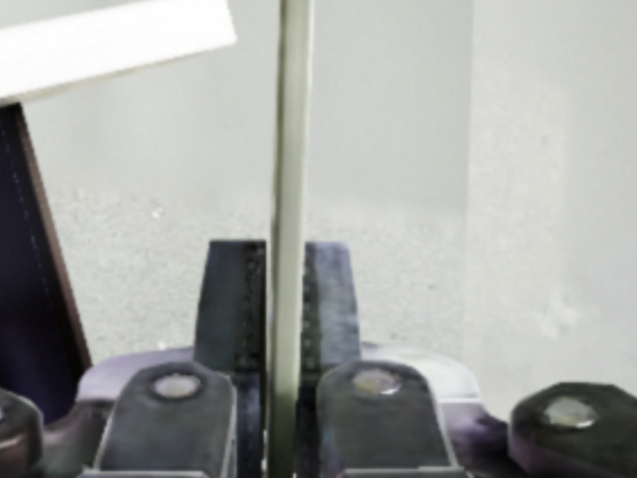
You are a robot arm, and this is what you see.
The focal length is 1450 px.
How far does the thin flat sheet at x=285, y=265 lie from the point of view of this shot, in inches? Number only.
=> 6
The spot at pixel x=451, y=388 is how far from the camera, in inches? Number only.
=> 6
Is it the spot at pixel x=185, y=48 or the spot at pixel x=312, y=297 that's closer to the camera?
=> spot at pixel x=312, y=297
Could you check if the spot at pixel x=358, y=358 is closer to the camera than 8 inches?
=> Yes.
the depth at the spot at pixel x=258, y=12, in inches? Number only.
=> 81
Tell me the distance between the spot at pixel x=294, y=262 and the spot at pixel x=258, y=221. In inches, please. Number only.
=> 74
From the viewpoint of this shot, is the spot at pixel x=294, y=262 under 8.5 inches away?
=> Yes.
